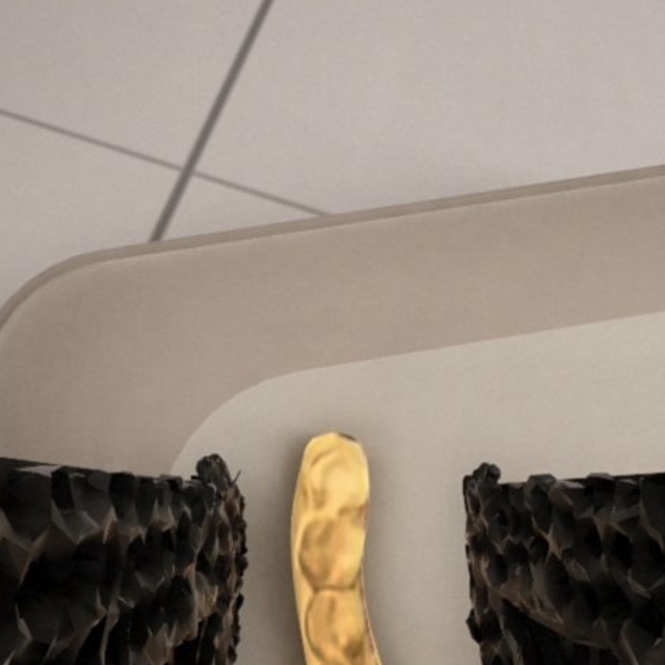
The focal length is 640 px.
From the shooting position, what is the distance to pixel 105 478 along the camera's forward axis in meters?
0.035

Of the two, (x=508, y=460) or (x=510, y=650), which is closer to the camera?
(x=510, y=650)

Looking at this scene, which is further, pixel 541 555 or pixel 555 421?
pixel 555 421

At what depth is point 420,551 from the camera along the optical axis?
0.120m

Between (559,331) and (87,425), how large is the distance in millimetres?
97

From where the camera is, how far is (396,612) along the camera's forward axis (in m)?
0.117

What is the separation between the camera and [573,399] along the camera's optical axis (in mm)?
130

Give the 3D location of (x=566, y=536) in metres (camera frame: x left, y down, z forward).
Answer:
(-0.020, 0.017, 0.056)

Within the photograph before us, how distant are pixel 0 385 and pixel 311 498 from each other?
0.254 feet

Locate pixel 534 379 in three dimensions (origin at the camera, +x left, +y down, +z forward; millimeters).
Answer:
(-40, 9, 130)

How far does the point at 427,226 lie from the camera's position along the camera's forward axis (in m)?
0.155

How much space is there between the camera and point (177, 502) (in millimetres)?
50

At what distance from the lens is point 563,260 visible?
141 millimetres

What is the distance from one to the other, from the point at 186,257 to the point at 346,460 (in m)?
0.068

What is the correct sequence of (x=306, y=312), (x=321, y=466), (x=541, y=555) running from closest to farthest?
(x=541, y=555), (x=321, y=466), (x=306, y=312)

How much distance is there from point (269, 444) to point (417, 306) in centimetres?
4.2

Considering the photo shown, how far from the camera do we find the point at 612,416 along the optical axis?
0.129 m

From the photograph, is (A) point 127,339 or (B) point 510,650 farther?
(A) point 127,339

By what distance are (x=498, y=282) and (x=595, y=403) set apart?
1.22 inches

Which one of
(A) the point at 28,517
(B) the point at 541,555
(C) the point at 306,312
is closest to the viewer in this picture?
(A) the point at 28,517

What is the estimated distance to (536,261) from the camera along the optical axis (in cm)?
14.1

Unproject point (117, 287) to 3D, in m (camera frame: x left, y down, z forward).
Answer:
(0.048, -0.010, 0.143)

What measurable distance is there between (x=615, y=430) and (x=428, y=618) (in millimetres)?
51
